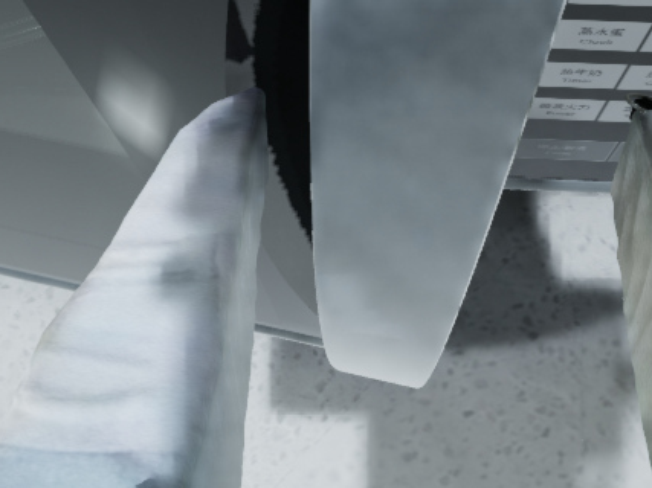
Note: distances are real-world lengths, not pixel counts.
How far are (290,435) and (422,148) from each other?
24.3 centimetres

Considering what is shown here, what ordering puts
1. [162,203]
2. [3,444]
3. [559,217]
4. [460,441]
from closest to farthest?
[3,444], [162,203], [460,441], [559,217]

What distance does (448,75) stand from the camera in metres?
0.078

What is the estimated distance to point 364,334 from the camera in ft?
0.470

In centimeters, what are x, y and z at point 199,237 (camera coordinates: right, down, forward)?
(-1.3, -0.1, 8.9)

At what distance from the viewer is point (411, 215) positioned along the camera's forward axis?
10.0cm

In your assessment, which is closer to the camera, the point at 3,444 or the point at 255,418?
the point at 3,444

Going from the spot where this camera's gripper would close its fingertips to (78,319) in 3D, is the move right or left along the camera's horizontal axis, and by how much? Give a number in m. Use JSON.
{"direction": "left", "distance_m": 0.041}

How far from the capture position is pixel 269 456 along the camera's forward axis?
0.315m

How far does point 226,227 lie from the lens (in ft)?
0.295

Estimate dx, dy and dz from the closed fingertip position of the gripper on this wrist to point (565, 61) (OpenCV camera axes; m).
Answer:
(0.042, -0.031, 0.102)

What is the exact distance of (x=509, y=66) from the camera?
75 millimetres

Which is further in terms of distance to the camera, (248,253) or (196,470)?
(248,253)

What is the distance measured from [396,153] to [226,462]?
0.035 metres

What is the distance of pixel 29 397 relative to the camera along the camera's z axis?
71 mm

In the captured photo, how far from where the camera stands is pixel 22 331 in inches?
13.06

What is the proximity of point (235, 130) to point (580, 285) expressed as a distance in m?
0.249

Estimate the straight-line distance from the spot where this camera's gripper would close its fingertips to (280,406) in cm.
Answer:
21.8

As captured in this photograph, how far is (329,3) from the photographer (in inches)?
2.92

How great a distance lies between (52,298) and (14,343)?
2.2 centimetres

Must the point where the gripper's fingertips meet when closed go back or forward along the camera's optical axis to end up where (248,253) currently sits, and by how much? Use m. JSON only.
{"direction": "back", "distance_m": 0.019}

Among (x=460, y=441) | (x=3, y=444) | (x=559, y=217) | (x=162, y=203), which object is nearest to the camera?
(x=3, y=444)

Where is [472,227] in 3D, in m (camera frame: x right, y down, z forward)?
(0.017, -0.002, 0.099)

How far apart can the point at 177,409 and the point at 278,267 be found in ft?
0.449

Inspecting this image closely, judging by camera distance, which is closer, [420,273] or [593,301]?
[420,273]

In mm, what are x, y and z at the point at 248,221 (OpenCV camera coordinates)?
(-9, -2, 99)
